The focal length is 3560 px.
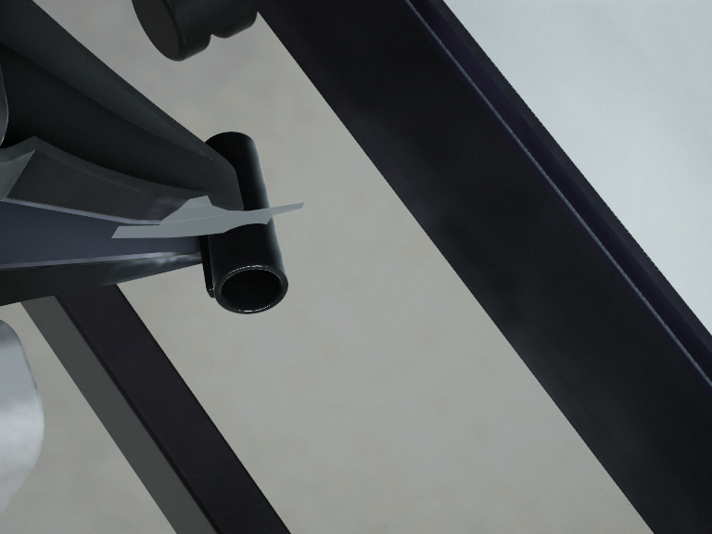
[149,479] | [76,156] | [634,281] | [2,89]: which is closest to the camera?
[2,89]

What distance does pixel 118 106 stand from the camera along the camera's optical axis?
681 mm

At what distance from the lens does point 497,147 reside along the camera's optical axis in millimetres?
794

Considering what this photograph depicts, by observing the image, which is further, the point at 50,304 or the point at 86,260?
the point at 50,304

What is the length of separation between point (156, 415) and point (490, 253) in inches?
16.36

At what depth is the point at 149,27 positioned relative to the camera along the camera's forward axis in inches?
66.13

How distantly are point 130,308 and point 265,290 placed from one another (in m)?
0.52

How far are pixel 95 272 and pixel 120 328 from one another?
0.52 meters

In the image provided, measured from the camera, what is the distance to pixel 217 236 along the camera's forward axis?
26.91 inches

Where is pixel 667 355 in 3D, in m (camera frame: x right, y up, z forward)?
(0.067, -0.019, 0.761)

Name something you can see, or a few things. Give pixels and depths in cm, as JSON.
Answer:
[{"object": "black marker cap", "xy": [249, 283], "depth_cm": 68.9}]

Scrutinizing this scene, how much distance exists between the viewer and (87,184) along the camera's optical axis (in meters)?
0.65

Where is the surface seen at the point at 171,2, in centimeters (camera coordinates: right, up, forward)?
(-8.5, 12.2, 164.5)

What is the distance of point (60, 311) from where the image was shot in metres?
1.21

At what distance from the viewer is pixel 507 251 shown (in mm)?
772

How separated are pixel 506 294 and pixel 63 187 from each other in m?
0.14

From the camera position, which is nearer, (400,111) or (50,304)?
(400,111)

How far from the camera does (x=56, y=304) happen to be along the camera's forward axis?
3.961 feet
